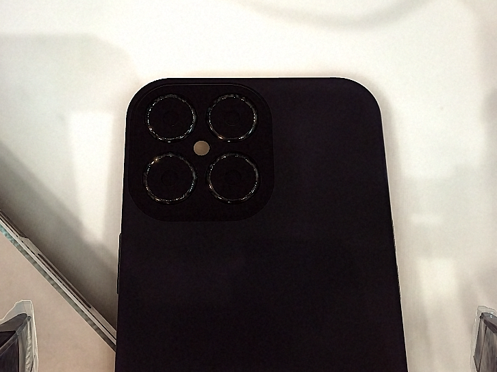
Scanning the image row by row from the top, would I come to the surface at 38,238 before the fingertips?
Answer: yep
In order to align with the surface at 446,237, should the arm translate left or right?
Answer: right
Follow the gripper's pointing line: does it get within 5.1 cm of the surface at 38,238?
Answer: nope
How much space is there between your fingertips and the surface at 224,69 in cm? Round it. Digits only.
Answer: 11
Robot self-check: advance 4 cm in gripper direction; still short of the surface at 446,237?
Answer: yep
